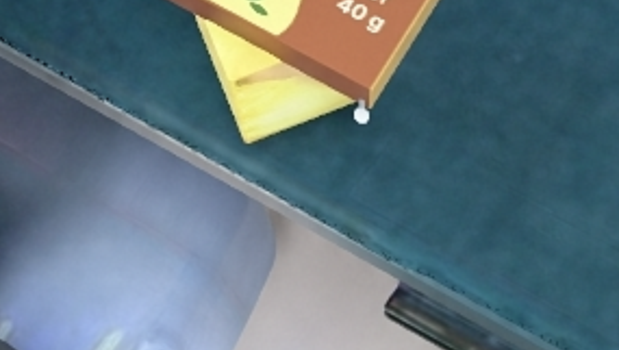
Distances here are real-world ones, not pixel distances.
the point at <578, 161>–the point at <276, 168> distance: 13.8cm
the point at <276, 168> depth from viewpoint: 45.6cm
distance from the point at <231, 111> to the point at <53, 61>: 9.5cm
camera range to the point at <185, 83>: 47.0cm
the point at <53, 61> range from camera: 47.9cm
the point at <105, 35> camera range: 47.9cm
